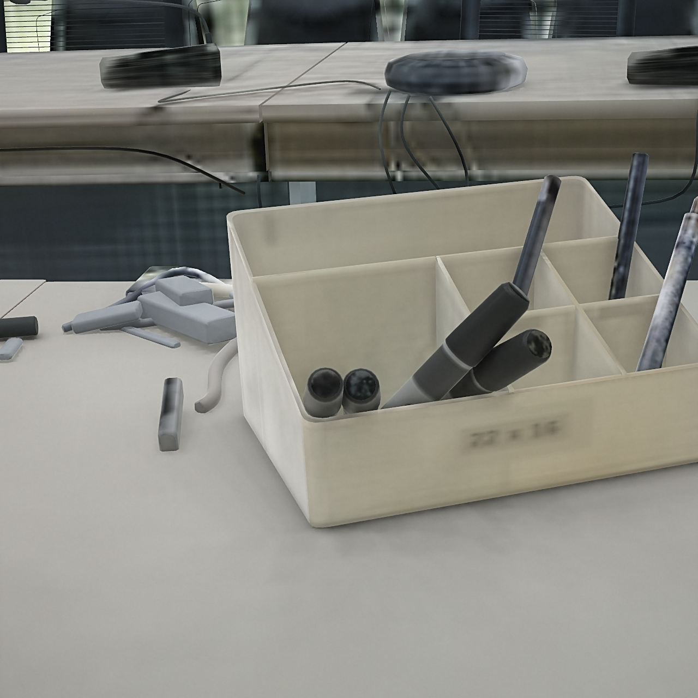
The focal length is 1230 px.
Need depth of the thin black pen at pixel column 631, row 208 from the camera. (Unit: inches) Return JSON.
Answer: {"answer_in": 27.3}
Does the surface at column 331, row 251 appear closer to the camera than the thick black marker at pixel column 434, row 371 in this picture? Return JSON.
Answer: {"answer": false}
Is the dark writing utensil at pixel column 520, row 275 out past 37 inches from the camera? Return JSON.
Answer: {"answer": false}
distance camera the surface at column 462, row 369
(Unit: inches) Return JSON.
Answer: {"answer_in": 22.9}
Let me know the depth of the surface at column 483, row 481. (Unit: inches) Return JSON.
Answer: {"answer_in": 24.0}
